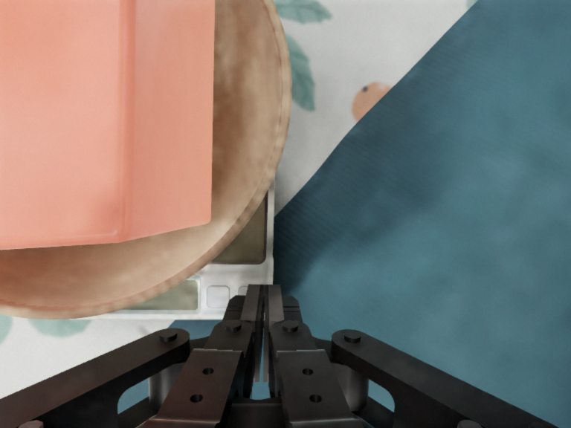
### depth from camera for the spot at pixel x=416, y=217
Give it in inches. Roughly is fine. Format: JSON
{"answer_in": 7}

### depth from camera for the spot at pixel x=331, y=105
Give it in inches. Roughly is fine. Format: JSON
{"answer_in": 7}

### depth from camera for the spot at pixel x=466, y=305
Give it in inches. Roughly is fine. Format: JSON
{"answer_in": 7}

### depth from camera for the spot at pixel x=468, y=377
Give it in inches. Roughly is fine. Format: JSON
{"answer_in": 7}

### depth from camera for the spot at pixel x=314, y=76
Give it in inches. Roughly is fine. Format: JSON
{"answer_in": 7}

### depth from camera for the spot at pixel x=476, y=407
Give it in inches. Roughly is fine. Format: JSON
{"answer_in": 3}

